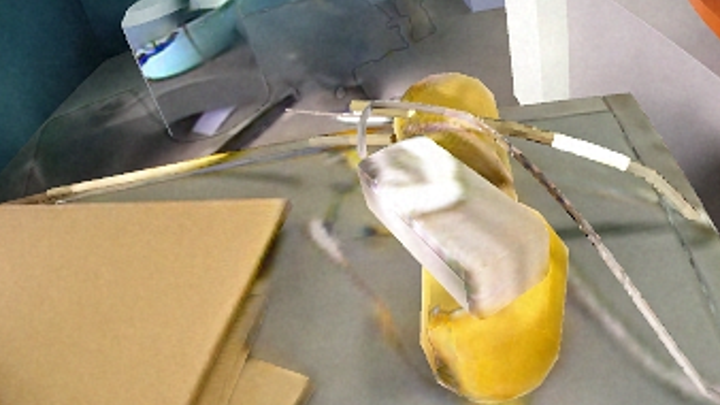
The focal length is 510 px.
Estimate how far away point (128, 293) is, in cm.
23.0
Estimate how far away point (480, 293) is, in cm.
13.9
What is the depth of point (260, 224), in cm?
25.1
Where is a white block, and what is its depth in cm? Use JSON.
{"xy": [491, 246], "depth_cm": 13.9}
